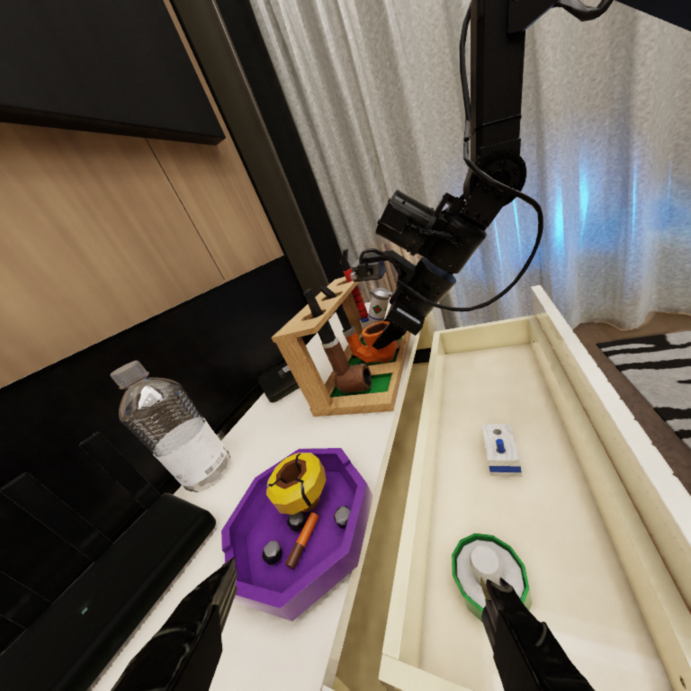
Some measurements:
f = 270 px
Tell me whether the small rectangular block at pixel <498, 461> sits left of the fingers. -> no
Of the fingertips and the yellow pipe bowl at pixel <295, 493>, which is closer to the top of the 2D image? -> the yellow pipe bowl at pixel <295, 493>
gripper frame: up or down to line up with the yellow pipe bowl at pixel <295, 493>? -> down
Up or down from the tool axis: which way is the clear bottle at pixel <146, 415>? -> down
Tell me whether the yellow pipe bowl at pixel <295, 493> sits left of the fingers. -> yes
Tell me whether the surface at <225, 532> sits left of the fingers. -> yes
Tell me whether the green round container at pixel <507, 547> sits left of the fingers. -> no
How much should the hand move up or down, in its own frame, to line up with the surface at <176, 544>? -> down by 0.161 m
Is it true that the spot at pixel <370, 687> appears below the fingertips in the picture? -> yes
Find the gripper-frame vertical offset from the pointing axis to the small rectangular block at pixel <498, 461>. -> down by 0.122 m
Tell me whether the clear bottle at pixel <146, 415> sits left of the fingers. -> yes
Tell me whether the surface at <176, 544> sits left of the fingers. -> yes
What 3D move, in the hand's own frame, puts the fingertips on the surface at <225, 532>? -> left by 0.117 m, then down by 0.139 m, then forward by 0.157 m
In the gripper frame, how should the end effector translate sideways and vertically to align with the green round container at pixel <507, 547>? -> right by 0.157 m, then down by 0.162 m
